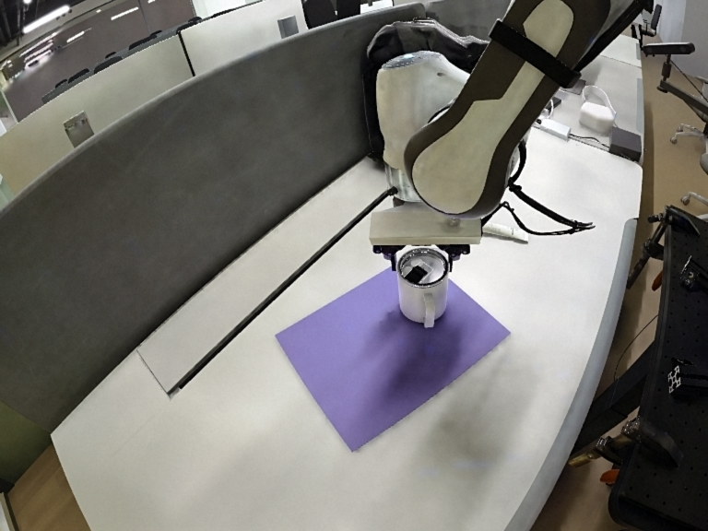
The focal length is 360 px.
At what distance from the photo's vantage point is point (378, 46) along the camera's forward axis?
0.74 meters

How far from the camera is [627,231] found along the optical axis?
0.68m

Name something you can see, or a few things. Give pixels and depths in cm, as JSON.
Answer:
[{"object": "dark grey box", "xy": [619, 141], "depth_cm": 88.2}, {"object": "cup lid", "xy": [418, 262], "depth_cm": 58.0}, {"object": "white tube", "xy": [515, 233], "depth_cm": 70.7}, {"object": "hub", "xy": [554, 126], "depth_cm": 100.1}, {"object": "white rounded block", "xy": [602, 115], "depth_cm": 94.7}, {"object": "white cup", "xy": [417, 298], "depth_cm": 56.0}]

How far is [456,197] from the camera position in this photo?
29.1 cm

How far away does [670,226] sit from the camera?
0.54 metres

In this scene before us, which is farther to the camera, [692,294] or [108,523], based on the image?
[692,294]

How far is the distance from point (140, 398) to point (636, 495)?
81.0 centimetres

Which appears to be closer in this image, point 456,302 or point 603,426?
point 456,302

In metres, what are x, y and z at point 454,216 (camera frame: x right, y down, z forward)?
(0.092, -0.045, 0.315)

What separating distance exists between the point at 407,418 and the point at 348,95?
0.78 metres

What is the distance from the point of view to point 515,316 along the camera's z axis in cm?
58.9

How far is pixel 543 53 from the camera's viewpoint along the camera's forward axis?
18.8cm

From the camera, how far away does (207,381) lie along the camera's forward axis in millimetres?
589

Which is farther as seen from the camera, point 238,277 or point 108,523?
point 238,277

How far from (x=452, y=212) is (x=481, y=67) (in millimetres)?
130

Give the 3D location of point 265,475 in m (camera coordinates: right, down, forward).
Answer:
(-0.134, 0.315, 0.463)

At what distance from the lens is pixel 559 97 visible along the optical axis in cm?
122.7

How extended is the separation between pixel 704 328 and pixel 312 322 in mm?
705
